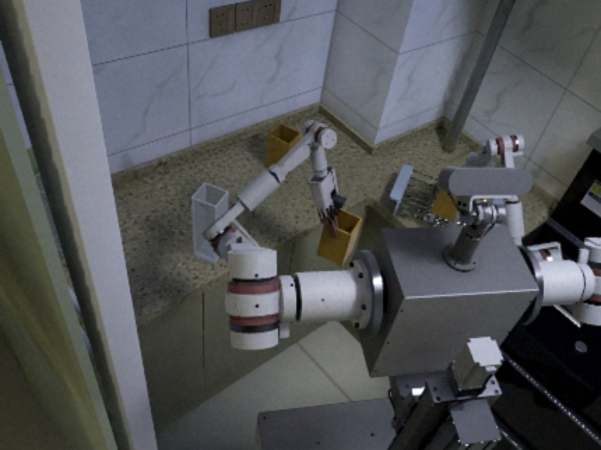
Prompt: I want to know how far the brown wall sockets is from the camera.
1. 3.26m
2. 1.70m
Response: 2

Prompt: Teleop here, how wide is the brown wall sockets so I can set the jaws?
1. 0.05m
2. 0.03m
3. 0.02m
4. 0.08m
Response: 4

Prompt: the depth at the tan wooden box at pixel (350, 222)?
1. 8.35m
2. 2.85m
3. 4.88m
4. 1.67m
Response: 4

